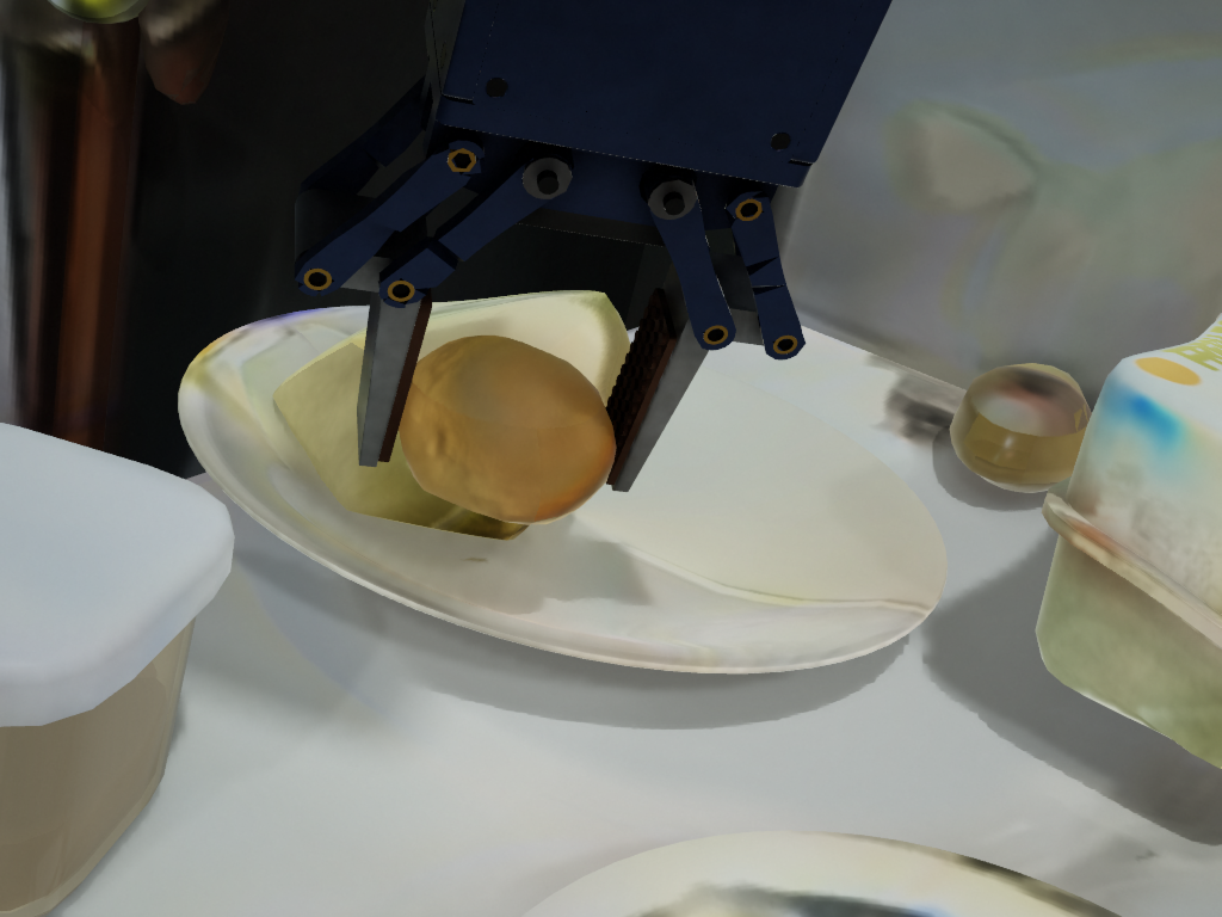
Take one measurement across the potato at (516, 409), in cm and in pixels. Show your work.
Physical span ≈ 4.6 cm
Endpoints: (483, 514), (536, 347)
Span in pixels = √((536 - 483)² + (514 - 347)²) = 175 px
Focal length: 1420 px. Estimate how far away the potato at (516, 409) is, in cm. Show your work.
Depth = focal length × physical span / span in pixels = 1420 × 4.6 / 175 = 37.3 cm
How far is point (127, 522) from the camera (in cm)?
27.5
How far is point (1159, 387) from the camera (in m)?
0.361
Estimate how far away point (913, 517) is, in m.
0.488
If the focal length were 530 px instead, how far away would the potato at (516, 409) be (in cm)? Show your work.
Depth = focal length × physical span / span in pixels = 530 × 4.6 / 175 = 13.9 cm
